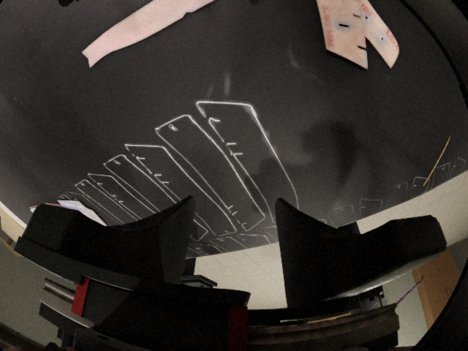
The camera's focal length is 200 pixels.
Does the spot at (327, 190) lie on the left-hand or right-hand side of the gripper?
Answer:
right
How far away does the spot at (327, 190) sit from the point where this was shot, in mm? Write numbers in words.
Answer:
two hundred sixty-nine millimetres
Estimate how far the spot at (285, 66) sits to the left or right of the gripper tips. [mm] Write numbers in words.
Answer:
forty-two millimetres to the right
